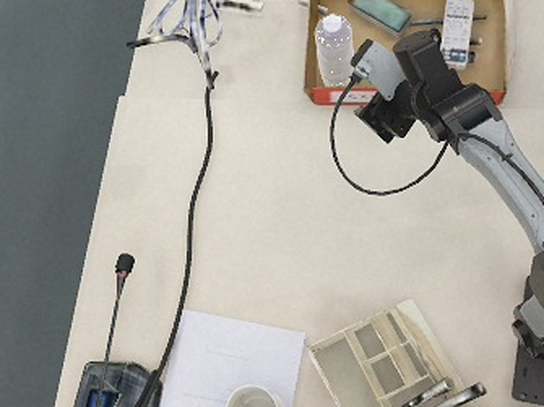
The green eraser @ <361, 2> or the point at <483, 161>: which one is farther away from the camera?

green eraser @ <361, 2>

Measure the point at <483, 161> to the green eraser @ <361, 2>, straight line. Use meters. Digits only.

0.62

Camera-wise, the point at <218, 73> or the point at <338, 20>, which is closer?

point at <338, 20>

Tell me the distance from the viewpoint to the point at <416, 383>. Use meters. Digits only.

1.74

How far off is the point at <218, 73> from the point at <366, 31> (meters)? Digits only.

0.27

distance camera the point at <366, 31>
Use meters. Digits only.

1.91

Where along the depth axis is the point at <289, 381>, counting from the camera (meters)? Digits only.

1.76

